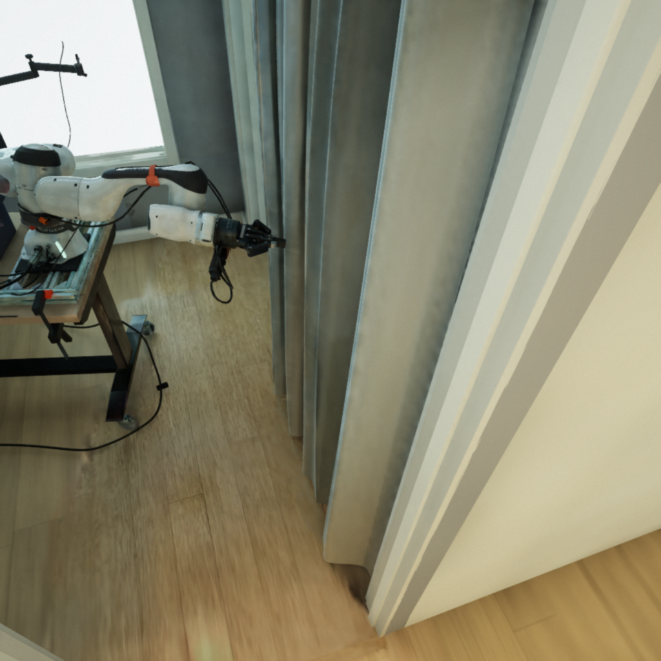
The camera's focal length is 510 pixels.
### I want the one farther from the camera, the spot at pixel 230,152 or the spot at pixel 638,616. Format: JSON
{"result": "spot at pixel 230,152"}

### Can you tell if the spot at pixel 101,406 is closer to the camera than the spot at pixel 474,33? Format: JSON
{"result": false}

### The spot at pixel 279,345 and the spot at pixel 615,77: distance (m)? Format: JSON
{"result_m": 1.71}

### Can you tell me which is farther away, the spot at pixel 279,345 or the spot at pixel 615,77? Format: JSON
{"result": "spot at pixel 279,345"}

### How far off is the spot at pixel 566,590 from whoever took this picture (m)? Format: JSON
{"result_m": 1.84}

### What's the length of the vector from the spot at pixel 101,406 to the spot at pixel 566,590 (m)? Format: JSON
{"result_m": 2.06}

